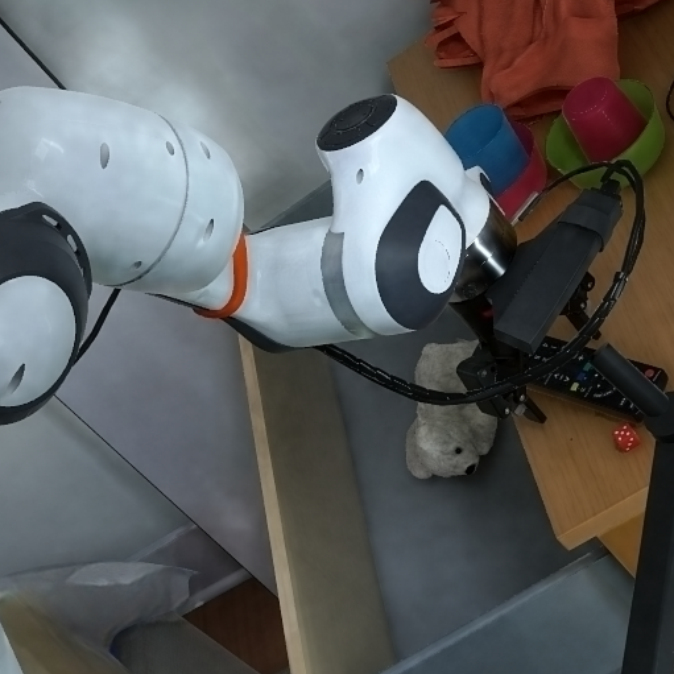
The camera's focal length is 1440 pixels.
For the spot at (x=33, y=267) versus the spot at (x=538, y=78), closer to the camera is the spot at (x=33, y=267).
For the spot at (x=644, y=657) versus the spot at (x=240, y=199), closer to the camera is the spot at (x=644, y=657).
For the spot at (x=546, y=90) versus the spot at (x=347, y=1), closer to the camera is the spot at (x=546, y=90).
